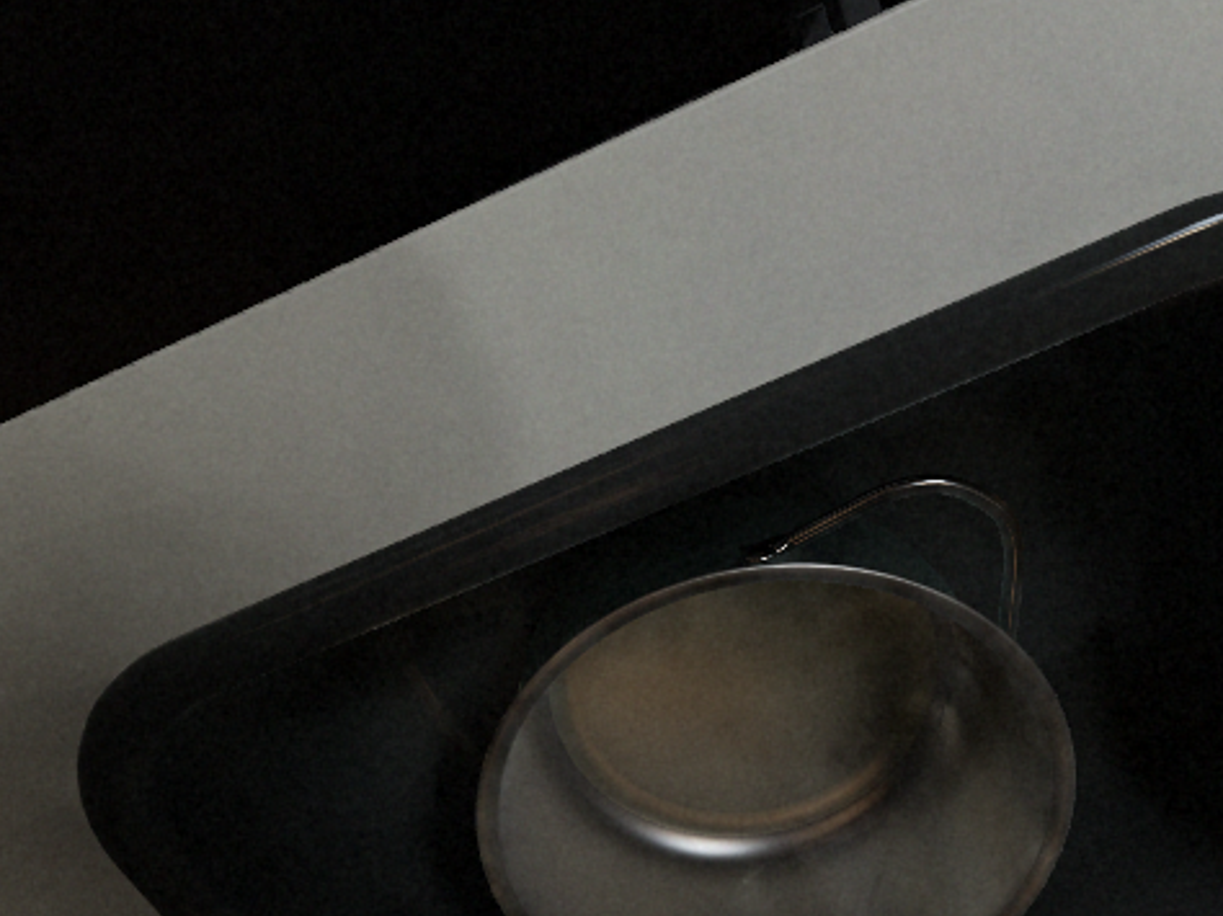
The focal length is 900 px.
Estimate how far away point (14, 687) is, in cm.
15.4
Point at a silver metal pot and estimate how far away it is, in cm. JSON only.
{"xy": [690, 770], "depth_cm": 23.9}
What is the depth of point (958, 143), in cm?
12.3
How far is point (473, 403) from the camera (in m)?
0.136
